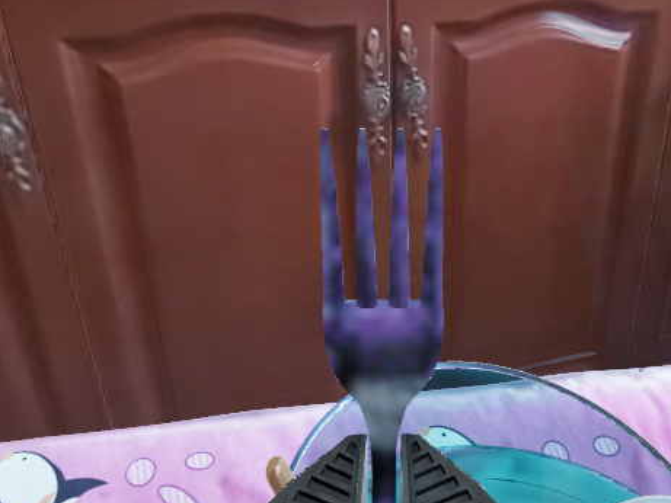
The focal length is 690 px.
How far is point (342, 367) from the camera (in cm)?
15.3
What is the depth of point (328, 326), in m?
0.149
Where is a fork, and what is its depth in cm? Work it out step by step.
Pixel: (395, 340)
Edge pixels: (327, 352), (439, 351)
Size in the image = √((439 − 327)² + (352 − 351)²) = 112 px
Real size ≈ 2.5 cm
Distance = focal length × real size ÷ size in the image = 690 × 2.5 ÷ 112 = 15.4 cm
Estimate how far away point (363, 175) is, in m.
0.130
